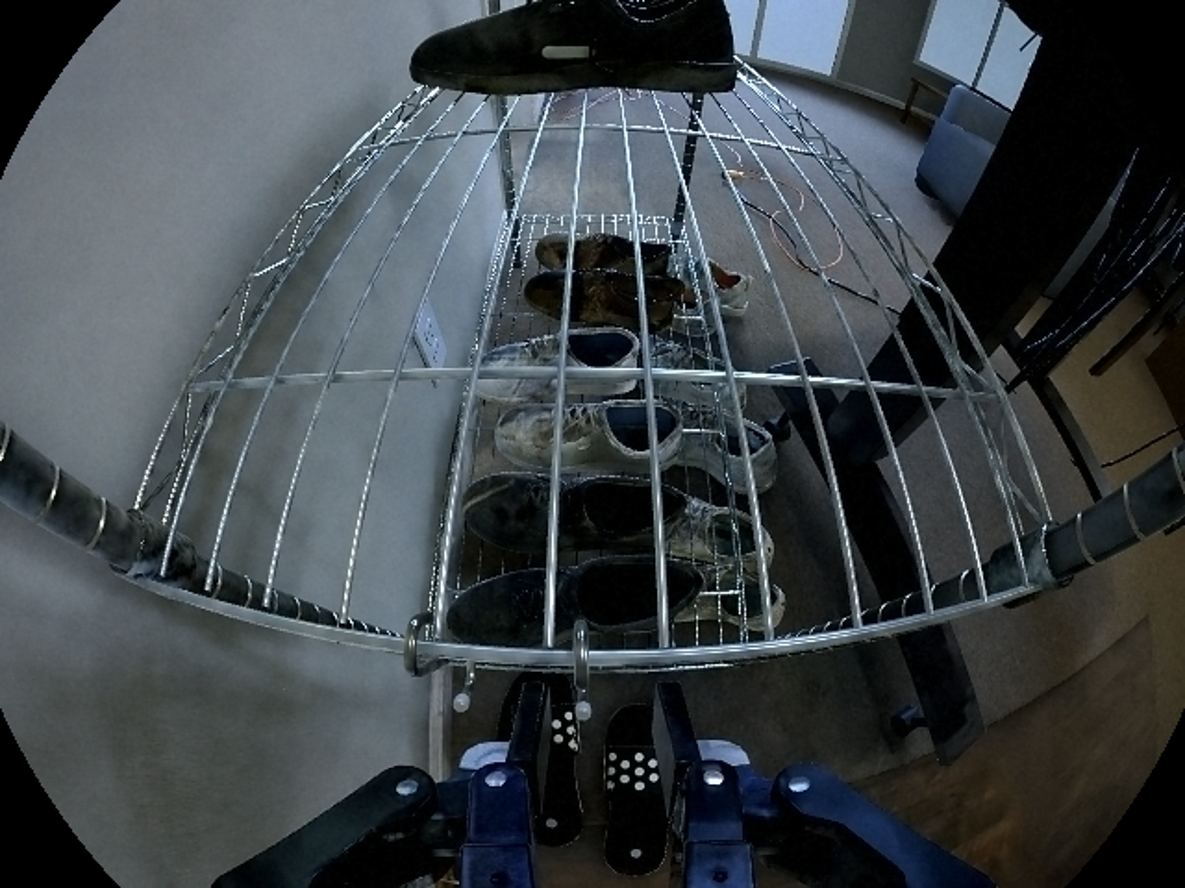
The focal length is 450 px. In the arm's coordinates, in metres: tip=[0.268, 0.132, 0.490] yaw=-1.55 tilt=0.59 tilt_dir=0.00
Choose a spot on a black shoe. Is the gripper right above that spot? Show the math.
Black shoe: at (508, 61)
Going straight down, the gripper lands at: (589, 683)
Gap right in the picture ≈ -0.074 m
Gap up in the picture ≈ 0.436 m
Picture right, in the arm's axes = (cos(yaw), sin(yaw)) = (cos(-1.55), sin(-1.55)) = (0.021, -1.000)
Picture up, in the arm's axes = (-sin(yaw), cos(yaw)) = (1.000, 0.021)
Move = gap right · picture right + gap up · picture up = -0.074 · (0.021, -1.000) + 0.436 · (1.000, 0.021) = (0.434, 0.083) m
New position = tip + move = (0.268, 0.132) + (0.434, 0.083) = (0.702, 0.215) m
Distance to move = √(0.434² + 0.083²) = 0.442 m
Lined up (within 0.02 m)? 0.442 ≥ 0.02, so no
